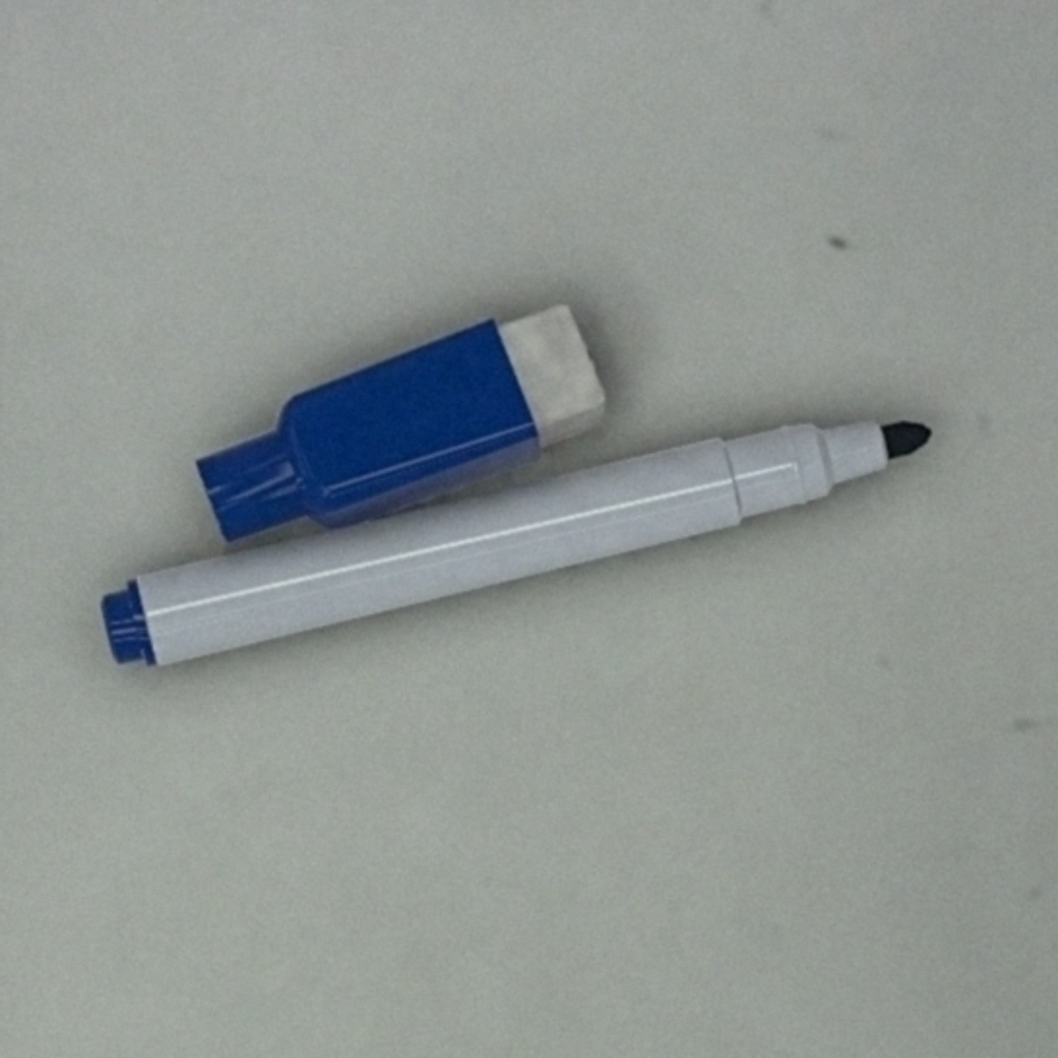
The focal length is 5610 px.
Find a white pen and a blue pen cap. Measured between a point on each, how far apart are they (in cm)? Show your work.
White pen: pixel (727, 487), depth ≈ 56.6 cm
Blue pen cap: pixel (394, 407), depth ≈ 56.2 cm
Difference in the image plane ≈ 3.4 cm
Depth difference = 56.6 − 56.2 = 0.4 cm
Total distance = √(difference in the image plane² + depth difference²) = √(3.4² + 0.4²) = 3.4 cm
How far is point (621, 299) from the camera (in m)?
0.580
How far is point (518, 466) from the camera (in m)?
0.572
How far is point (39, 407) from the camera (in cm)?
57.6
